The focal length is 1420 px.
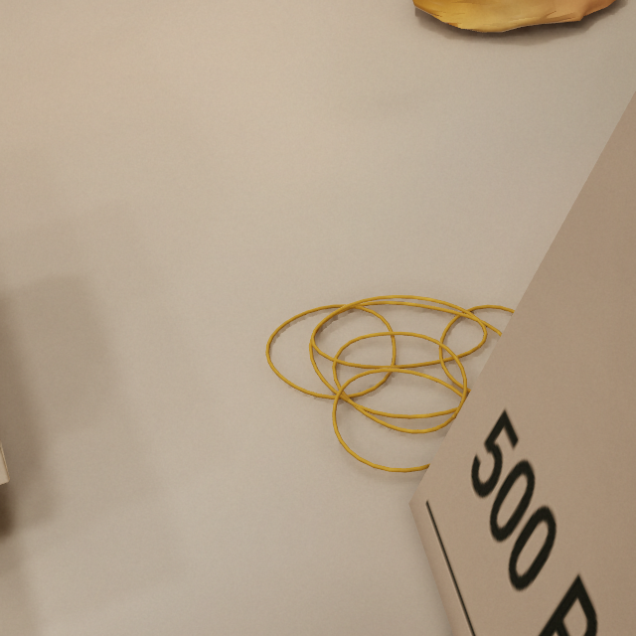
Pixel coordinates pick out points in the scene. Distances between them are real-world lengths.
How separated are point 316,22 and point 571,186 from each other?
20.3 centimetres

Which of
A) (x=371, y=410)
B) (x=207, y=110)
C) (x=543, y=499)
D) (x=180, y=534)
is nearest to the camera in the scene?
(x=543, y=499)

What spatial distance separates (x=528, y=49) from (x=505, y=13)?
0.072 ft

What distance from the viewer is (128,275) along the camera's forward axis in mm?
581

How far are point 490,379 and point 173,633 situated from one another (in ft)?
0.406

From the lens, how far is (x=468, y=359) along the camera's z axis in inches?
20.58

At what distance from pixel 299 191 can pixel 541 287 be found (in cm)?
22.0

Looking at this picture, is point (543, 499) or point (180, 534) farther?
point (180, 534)

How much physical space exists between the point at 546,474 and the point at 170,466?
14.9 centimetres

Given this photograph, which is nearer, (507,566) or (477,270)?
(507,566)

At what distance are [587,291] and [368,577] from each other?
0.117 m

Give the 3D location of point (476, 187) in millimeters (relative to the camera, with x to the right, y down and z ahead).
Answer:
(68, -56, 611)

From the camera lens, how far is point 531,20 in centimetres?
70.7

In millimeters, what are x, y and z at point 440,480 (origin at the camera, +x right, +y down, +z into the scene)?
(39, 51, 450)

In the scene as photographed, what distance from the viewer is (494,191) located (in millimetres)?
608

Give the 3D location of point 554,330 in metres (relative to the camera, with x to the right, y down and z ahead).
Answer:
(0.067, 0.004, 0.407)

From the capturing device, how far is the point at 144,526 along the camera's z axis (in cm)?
47.0

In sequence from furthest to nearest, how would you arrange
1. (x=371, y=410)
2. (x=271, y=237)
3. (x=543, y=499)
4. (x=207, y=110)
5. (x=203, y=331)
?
1. (x=207, y=110)
2. (x=271, y=237)
3. (x=203, y=331)
4. (x=371, y=410)
5. (x=543, y=499)

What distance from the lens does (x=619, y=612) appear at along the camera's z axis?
0.352 metres

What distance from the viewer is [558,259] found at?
0.412m

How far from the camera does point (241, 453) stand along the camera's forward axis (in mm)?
493

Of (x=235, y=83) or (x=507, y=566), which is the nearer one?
(x=507, y=566)

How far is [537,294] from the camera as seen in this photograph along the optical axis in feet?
1.377
